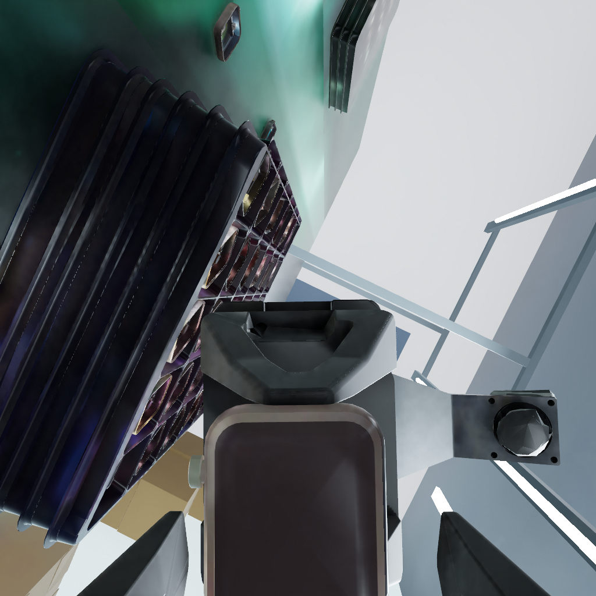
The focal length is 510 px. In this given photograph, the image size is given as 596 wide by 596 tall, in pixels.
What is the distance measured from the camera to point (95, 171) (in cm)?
31.7

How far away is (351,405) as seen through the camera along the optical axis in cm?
10.5

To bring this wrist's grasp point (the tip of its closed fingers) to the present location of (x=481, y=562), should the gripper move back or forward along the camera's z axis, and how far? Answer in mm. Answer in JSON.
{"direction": "back", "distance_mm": 24}

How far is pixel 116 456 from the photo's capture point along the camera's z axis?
1.071ft

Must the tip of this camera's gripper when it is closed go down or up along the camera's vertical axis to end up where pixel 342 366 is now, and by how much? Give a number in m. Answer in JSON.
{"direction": "up", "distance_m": 0.031}

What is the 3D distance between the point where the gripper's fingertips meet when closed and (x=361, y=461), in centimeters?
1.9

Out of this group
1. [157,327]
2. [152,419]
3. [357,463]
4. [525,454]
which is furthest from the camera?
[152,419]

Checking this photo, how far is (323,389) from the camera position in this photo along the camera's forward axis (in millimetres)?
107

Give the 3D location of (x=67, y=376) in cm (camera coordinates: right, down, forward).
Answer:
(-14.6, 5.0, 32.1)

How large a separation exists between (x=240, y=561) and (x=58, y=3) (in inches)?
11.49

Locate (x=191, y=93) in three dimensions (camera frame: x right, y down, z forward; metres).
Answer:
(-0.068, -0.130, 0.321)

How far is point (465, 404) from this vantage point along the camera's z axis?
20.4 centimetres

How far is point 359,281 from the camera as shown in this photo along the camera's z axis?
185.0cm

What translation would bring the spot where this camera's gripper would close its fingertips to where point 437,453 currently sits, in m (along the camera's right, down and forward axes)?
(0.054, 0.014, 0.102)

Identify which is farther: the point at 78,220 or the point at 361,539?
the point at 78,220

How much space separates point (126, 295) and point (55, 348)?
0.195 feet

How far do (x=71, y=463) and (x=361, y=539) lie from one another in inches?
11.27

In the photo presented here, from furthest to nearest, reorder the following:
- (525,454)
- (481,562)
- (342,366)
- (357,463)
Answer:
(525,454) → (342,366) → (357,463) → (481,562)

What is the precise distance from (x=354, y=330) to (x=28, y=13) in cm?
23.5

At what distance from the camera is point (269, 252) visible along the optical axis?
1.993 ft

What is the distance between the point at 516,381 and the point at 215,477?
194.8cm

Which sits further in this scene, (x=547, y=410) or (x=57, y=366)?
(x=57, y=366)

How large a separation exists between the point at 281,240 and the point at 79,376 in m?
0.380

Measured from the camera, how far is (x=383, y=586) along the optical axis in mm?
100

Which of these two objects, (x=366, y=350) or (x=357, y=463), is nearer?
(x=357, y=463)

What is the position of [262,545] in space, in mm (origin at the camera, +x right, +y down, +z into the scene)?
(-7, 48, 99)

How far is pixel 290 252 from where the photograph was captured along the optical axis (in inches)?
73.28
